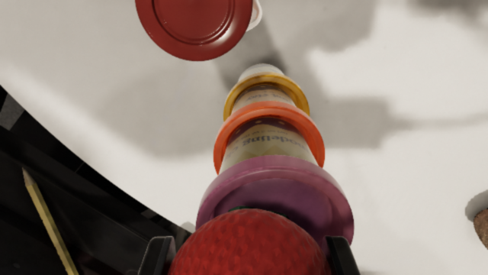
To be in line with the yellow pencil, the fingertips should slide 15 cm to the left.
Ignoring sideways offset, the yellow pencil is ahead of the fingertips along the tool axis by 13 cm.
